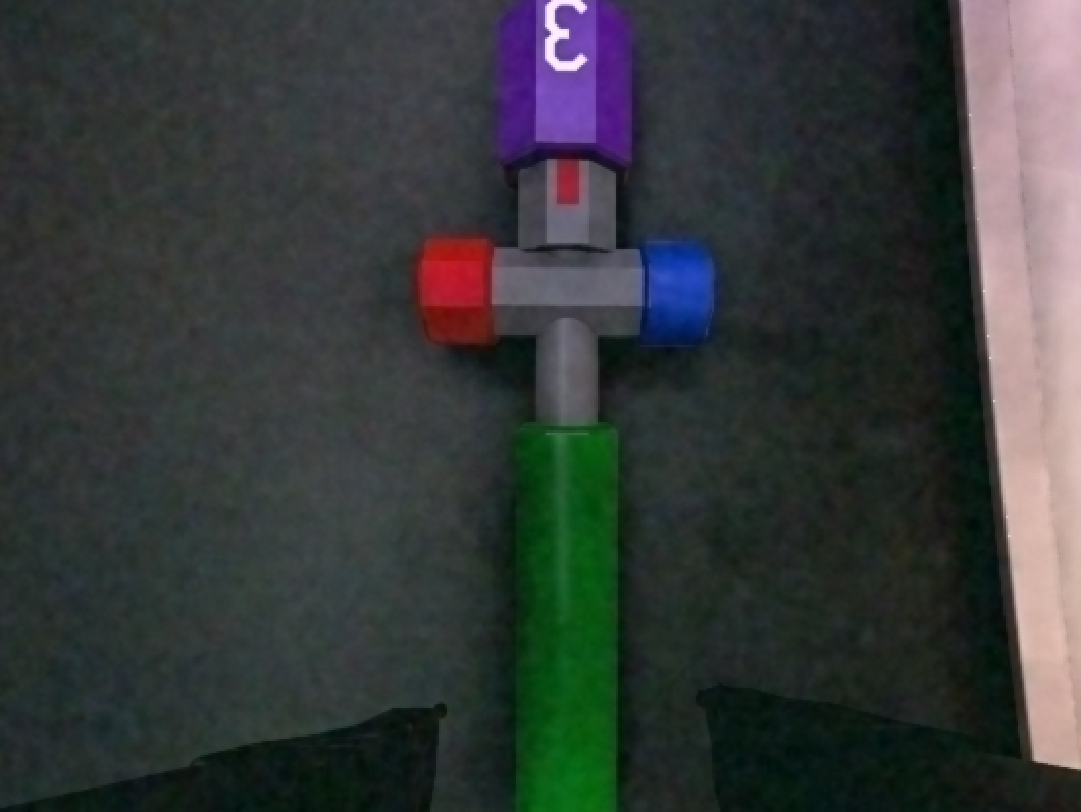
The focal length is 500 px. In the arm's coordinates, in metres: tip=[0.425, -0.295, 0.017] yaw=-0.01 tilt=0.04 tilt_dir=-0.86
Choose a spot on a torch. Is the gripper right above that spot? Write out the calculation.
Torch: pixel (563, 517)
Where the gripper would land: (569, 640)
Offset right in the image ≈ -0.001 m
Offset up in the image ≈ 0.022 m
Image right, in the arm's axes = (cos(yaw), sin(yaw)) = (cos(-0.01), sin(-0.01)) = (1.000, -0.010)
Image up, in the arm's axes = (-sin(yaw), cos(yaw)) = (0.010, 1.000)
Move = offset right * image right + offset up * image up = -0.001 * (1.000, -0.010) + 0.022 * (0.010, 1.000) = (-0.001, 0.022) m
Target = tip + move = (0.425, -0.295) + (-0.001, 0.022) = (0.424, -0.273) m
Length of the move = sqrt((-0.001)^2 + 0.022^2) = 0.022 m
Lined up (within 0.02 m)? 0.022 >= 0.02, so no
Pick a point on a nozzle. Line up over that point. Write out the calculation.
Nozzle: pixel (582, 43)
Where the gripper would land: (569, 640)
Offset right in the image ≈ 0.002 m
Offset up in the image ≈ 0.102 m
Image right, in the arm's axes = (cos(yaw), sin(yaw)) = (cos(-0.01), sin(-0.01)) = (1.000, -0.010)
Image up, in the arm's axes = (-sin(yaw), cos(yaw)) = (0.010, 1.000)
Move = offset right * image right + offset up * image up = 0.002 * (1.000, -0.010) + 0.102 * (0.010, 1.000) = (0.003, 0.102) m
Target = tip + move = (0.425, -0.295) + (0.003, 0.102) = (0.428, -0.193) m
Length of the move = sqrt(0.003^2 + 0.102^2) = 0.102 m
Lined up already (within 0.02 m)? 0.102 >= 0.02, so no
